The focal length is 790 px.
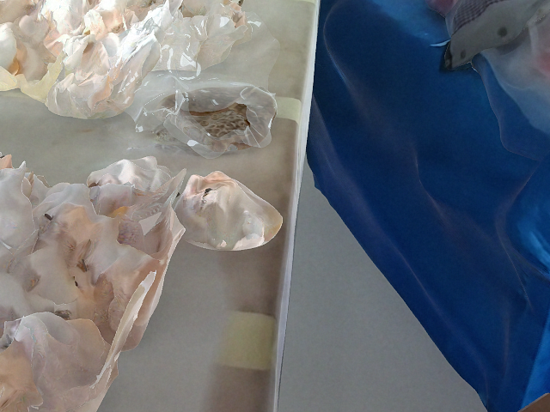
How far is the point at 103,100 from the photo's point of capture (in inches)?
27.39

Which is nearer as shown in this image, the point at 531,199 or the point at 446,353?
the point at 531,199

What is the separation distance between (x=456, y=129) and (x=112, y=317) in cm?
88.8

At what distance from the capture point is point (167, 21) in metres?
0.69

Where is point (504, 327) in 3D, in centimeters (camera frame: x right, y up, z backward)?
(38.1, -20.2, -131.2)

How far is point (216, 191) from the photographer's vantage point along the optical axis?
53.5 centimetres

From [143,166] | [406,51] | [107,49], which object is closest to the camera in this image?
[143,166]

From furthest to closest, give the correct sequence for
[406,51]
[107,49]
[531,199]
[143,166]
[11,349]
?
1. [406,51]
2. [531,199]
3. [107,49]
4. [143,166]
5. [11,349]

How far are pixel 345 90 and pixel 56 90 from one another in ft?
3.14

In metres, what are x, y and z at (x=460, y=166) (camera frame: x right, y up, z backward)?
(0.297, 0.063, -1.269)

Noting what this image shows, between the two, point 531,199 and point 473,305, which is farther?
point 473,305

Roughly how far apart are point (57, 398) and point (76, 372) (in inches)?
0.81

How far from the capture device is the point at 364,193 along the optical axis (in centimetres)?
159.0

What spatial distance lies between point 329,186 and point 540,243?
799mm

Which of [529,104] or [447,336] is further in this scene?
[447,336]

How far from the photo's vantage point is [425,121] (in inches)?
51.81

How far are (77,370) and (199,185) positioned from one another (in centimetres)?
16.6

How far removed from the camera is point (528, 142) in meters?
1.11

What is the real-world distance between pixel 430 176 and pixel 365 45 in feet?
0.90

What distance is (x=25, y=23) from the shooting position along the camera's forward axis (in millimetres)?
770

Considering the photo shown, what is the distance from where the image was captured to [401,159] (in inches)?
57.39

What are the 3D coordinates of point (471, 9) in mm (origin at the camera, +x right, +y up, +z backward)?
(306, 306, -1235)

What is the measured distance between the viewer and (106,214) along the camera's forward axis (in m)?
0.52
